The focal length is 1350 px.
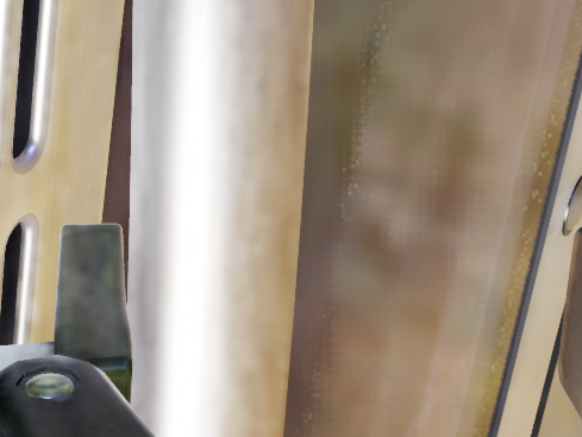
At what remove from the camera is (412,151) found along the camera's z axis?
47.6cm

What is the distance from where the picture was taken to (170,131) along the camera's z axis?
0.20 m

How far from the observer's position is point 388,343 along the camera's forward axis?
0.53 m

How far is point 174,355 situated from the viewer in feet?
0.71

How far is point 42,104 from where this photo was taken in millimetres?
247

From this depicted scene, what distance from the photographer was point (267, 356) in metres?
0.23

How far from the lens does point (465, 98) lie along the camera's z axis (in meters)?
0.51

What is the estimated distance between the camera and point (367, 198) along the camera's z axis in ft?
1.47
